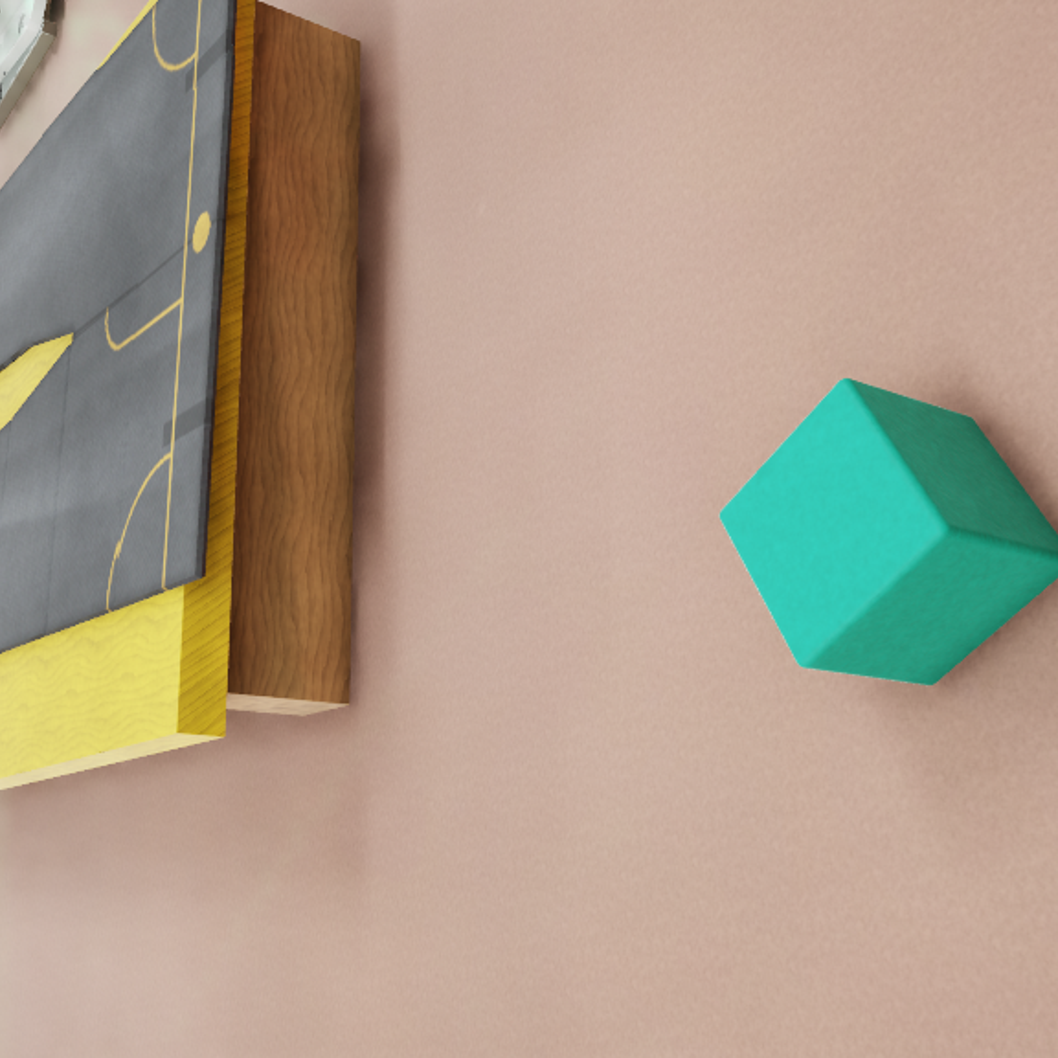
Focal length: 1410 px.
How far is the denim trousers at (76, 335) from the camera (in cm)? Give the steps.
Actual span ≈ 29.1 cm
Edge pixels: (36, 640), (114, 51)
Span in the image = sqrt((114 - 36)^2 + (640 - 51)^2) = 594 px
Distance from the camera = focal length * actual span / span in the image = 1410 * 29.1 / 594 = 69.1 cm
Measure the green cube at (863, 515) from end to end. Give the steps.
Actual span ≈ 6.9 cm
Edge pixels: (791, 432), (977, 648)
Span in the image = sqrt((977 - 791)^2 + (648 - 432)^2) = 285 px
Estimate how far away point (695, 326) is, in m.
0.449
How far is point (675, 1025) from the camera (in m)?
0.411
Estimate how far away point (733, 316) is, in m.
0.435
